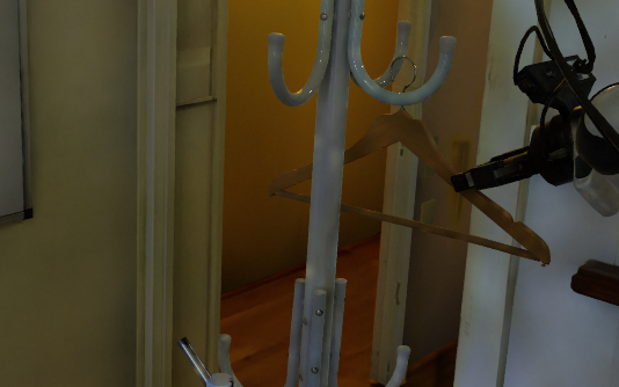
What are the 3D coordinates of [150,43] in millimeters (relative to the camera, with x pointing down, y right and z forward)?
(-340, -361, 2126)

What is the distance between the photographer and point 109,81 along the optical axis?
208.5 cm

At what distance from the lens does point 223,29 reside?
2304mm

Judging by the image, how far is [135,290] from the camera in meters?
2.29

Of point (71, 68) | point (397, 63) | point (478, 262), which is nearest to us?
point (397, 63)

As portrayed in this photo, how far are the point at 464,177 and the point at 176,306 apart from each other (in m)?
1.39

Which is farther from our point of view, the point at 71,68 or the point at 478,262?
the point at 71,68

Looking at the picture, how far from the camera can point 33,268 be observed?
2040 millimetres

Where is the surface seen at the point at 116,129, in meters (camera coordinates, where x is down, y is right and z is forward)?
(-0.146, -0.437, 2.132)

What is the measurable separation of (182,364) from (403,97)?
156.2 cm

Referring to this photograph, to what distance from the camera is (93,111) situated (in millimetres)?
2069

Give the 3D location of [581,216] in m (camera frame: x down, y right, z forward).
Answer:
(0.036, 0.438, 1.539)

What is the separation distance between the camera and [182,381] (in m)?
2.51

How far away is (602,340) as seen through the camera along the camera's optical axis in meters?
1.56

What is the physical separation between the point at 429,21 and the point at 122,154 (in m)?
1.21

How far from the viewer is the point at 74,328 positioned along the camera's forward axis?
217.2cm

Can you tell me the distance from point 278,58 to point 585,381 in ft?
2.92

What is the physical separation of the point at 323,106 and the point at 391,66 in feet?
0.43

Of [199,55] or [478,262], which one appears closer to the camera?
[478,262]

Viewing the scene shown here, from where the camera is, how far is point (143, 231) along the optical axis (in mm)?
2259

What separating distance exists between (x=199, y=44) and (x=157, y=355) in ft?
2.54

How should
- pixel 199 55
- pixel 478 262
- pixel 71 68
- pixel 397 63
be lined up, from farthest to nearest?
pixel 199 55, pixel 71 68, pixel 478 262, pixel 397 63
